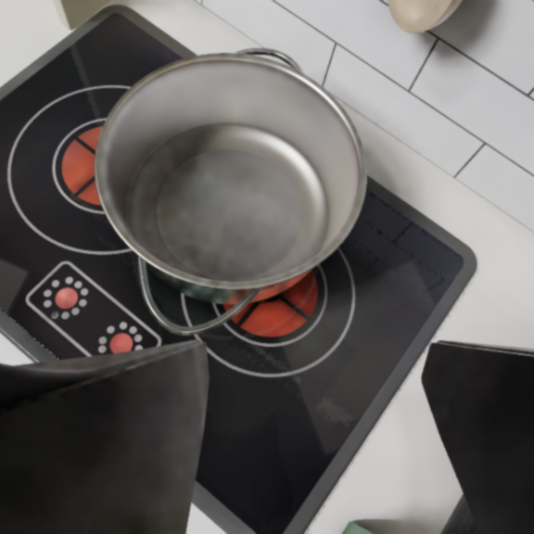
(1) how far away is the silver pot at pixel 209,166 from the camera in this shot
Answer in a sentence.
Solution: Seen from the camera, the silver pot lies at a depth of 27.6 cm.
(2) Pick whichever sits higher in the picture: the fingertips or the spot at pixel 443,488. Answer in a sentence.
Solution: The fingertips are higher in the picture.
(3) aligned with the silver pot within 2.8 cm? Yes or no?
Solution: no
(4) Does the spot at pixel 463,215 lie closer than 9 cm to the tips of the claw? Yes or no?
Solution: no
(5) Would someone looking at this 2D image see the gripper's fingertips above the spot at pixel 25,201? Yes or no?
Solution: No.
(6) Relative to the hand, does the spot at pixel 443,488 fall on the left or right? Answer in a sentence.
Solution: To line up with the spot at pixel 443,488, the gripper must shift right.
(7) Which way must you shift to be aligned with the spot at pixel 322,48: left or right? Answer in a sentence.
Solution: The spot at pixel 322,48 is positioned to the gripper's right.
